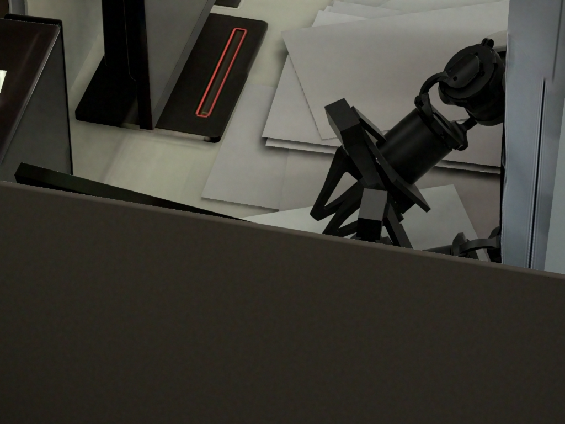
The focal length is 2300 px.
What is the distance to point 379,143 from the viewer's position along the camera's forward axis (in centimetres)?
231.8

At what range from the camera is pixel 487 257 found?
2475mm

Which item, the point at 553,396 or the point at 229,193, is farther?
the point at 229,193

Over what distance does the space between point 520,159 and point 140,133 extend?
733 mm

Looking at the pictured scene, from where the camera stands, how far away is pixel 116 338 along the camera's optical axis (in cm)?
172.0

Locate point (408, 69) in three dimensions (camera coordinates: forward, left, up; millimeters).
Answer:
(2704, -148, 167)

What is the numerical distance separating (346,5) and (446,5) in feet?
0.40

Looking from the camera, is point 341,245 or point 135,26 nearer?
point 341,245

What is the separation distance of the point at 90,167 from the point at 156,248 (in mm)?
954

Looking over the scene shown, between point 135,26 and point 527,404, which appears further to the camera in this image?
point 135,26

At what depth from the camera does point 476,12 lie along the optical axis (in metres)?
2.79

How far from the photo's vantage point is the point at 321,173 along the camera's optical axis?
2580mm

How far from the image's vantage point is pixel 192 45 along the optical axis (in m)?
2.57

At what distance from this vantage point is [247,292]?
1656 mm

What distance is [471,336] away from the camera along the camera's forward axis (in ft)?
5.35

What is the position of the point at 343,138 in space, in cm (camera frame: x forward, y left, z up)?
(225.4, -6.0, 7.2)

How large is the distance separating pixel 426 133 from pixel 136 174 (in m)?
0.42

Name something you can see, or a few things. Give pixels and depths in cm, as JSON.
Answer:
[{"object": "white paper", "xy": [292, 100], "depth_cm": 266.2}]
